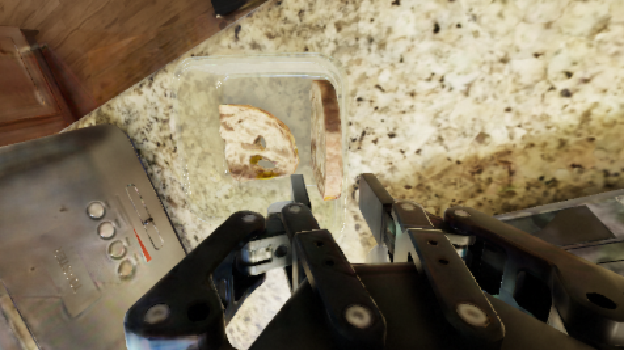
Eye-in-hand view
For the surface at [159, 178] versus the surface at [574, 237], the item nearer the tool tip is the surface at [574, 237].
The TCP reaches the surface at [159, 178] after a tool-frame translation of 0.183 m to the left, 0.087 m down and 0.222 m forward.
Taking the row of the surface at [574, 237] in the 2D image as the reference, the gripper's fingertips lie above it.
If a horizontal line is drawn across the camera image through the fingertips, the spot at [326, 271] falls below it.
